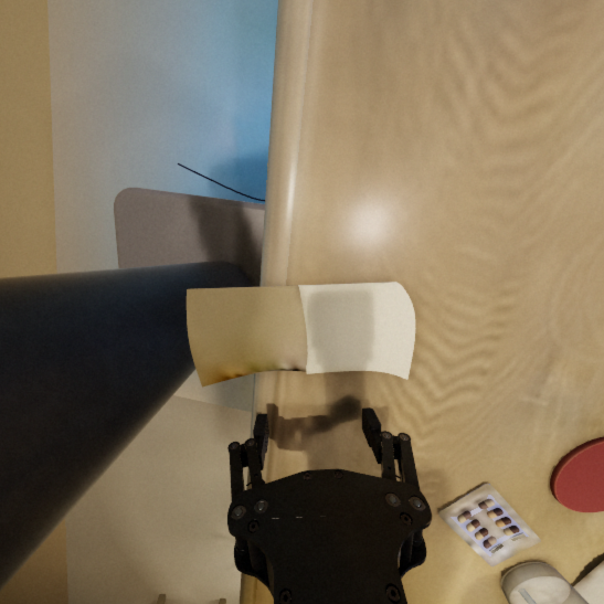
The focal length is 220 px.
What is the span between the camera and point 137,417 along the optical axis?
164mm

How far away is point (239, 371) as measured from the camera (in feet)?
0.564

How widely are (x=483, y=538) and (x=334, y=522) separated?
26.9 cm

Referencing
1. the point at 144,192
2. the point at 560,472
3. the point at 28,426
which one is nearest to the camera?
the point at 28,426

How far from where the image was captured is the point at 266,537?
83 millimetres

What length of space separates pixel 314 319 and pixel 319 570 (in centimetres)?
12.4

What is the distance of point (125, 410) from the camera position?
14.9 centimetres

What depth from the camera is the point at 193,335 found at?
0.168 meters

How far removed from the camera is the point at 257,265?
0.602 meters

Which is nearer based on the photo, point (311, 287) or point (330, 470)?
point (330, 470)

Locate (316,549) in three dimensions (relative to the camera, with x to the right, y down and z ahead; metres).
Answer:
(0.005, 0.097, 0.079)

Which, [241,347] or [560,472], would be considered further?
[560,472]

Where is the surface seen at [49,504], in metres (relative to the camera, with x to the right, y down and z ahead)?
(-0.128, 0.103, 0.100)

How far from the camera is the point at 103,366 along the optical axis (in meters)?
0.139

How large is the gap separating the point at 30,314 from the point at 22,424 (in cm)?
6.5

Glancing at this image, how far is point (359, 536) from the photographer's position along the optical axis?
0.083 meters

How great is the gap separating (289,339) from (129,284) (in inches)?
6.76
